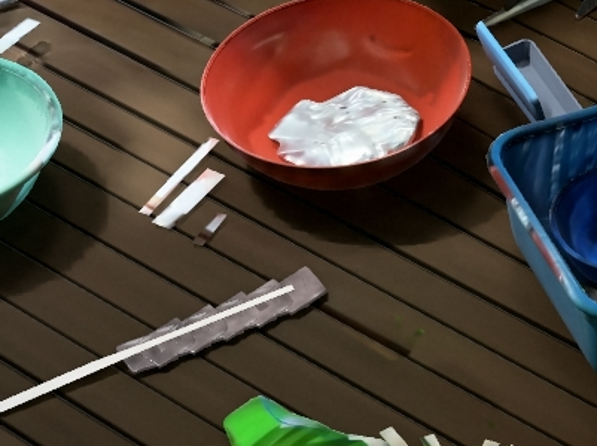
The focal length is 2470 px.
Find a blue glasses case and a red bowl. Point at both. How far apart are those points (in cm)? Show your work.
Blue glasses case: pixel (517, 73), depth ≈ 268.7 cm
Red bowl: pixel (235, 104), depth ≈ 272.0 cm
Difference in the image plane ≈ 31.1 cm
Depth difference = 272.0 − 268.7 = 3.3 cm
Total distance = √(difference in the image plane² + depth difference²) = √(31.1² + 3.3²) = 31.3 cm
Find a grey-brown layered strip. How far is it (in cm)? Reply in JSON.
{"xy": [305, 286], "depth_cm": 253.4}
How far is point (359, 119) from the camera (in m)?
2.704
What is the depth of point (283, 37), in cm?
277.5
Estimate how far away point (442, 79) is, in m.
2.726
